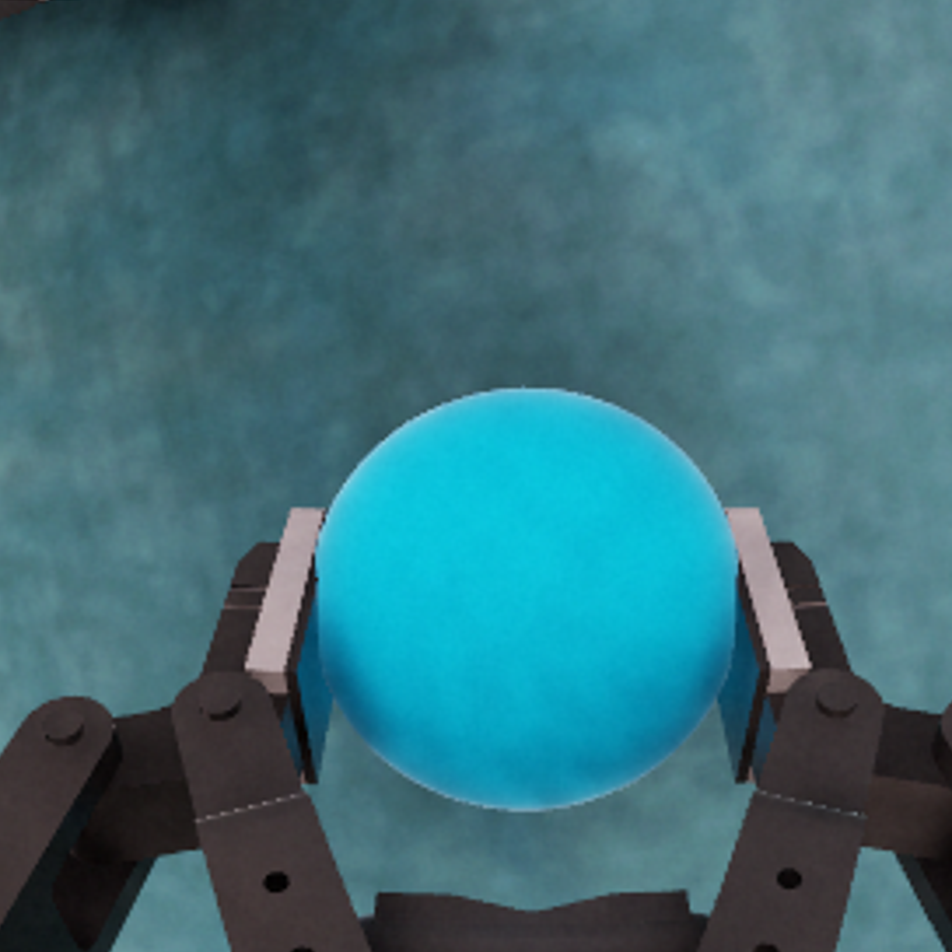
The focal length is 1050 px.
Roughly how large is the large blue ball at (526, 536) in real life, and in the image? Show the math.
Real size ≈ 5.7 cm
Opposite edges: (526, 388), (526, 812)
Size in pixels = 812 - 388 = 424 px
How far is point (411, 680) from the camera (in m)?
0.122
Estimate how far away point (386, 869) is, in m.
0.212
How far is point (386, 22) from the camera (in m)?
0.203
